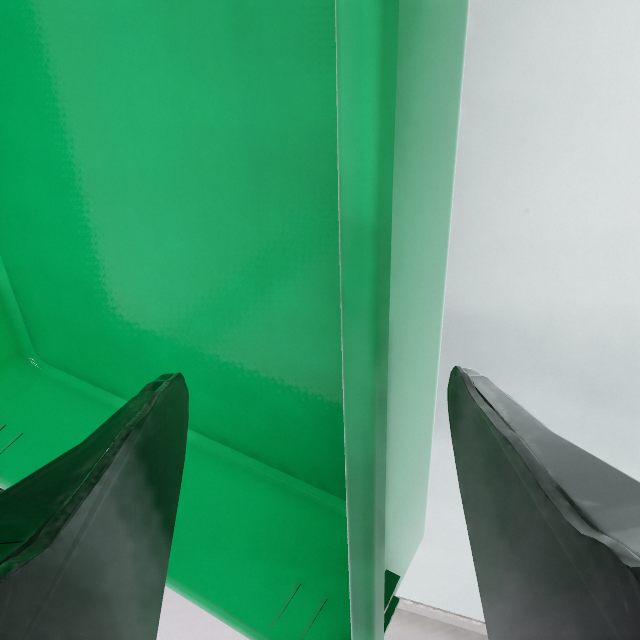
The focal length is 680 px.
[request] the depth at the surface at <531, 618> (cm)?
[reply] 9.4
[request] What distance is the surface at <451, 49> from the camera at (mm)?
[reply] 149
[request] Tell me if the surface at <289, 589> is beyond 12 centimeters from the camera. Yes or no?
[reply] yes
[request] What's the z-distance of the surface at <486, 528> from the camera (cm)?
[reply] 11.6
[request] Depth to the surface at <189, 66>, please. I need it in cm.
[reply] 20.5
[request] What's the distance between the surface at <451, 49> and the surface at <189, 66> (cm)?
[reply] 9.0
